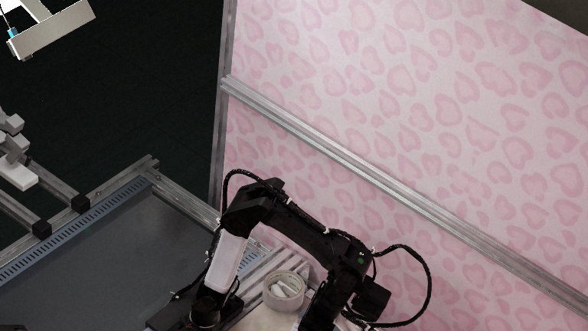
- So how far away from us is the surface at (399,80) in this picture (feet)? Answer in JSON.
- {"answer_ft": 8.9}
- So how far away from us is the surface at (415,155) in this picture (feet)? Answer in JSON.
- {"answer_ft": 9.1}
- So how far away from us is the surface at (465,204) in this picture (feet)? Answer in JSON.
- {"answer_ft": 9.0}
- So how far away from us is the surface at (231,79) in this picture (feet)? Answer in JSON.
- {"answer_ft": 10.0}
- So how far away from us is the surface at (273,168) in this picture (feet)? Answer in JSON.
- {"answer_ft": 10.2}
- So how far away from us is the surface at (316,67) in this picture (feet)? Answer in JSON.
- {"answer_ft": 9.4}
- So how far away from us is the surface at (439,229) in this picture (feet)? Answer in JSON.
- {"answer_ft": 9.3}
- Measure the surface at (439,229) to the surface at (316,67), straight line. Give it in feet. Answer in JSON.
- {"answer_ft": 1.4}
